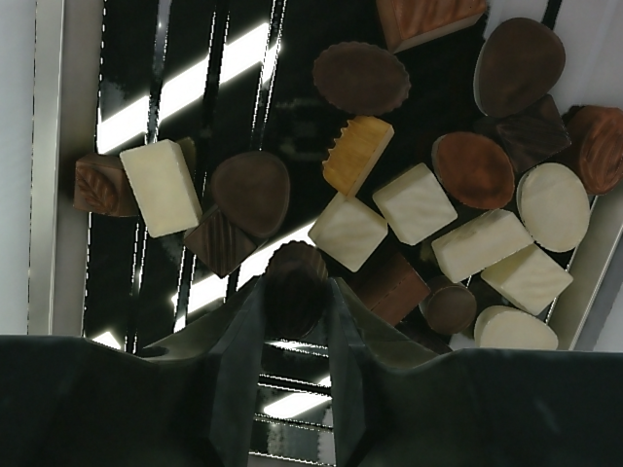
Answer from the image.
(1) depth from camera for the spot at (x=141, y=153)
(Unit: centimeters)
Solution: 15.5 cm or so.
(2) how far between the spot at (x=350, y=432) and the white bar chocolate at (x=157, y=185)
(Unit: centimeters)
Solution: About 12.0 cm.
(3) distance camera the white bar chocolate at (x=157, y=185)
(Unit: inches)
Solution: 6.3 in.
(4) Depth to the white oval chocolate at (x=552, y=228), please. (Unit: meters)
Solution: Estimated at 0.168 m.
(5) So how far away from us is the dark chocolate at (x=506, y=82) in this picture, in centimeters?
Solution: Its depth is about 14.8 cm.
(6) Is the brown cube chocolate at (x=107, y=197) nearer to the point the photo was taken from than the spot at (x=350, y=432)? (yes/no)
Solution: No
